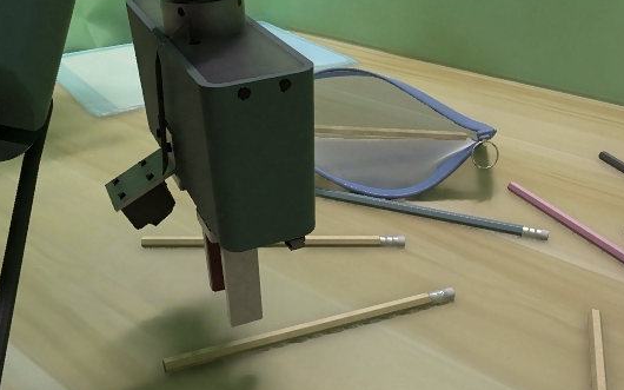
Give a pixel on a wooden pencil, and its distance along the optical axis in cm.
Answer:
(329,326), 44.1 cm

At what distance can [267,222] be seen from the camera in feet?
0.995

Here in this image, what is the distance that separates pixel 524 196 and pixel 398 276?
0.517ft

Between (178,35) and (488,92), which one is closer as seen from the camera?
(178,35)

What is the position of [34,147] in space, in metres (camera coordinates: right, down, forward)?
(-0.078, -0.013, 0.207)

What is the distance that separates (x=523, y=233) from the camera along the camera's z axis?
54.7 cm

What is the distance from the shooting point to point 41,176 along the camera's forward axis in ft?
2.065

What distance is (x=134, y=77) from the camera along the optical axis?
2.821 feet

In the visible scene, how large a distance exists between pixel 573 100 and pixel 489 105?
0.311ft

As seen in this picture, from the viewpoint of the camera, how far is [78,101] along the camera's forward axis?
0.794 metres

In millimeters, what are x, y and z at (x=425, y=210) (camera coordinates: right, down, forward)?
(86, 12, 570)

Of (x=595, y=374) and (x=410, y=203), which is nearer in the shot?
(x=595, y=374)

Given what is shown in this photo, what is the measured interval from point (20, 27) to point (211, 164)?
11.9cm

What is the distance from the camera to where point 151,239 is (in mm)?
524

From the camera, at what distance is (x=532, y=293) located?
19.07 inches

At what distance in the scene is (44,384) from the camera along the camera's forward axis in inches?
15.63

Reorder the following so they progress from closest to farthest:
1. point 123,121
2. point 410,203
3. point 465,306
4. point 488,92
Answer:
point 465,306, point 410,203, point 123,121, point 488,92

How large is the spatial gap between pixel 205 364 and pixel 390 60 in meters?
0.605

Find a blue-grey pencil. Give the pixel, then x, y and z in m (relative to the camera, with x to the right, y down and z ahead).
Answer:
(334,193), at (0.018, -0.001, 0.594)
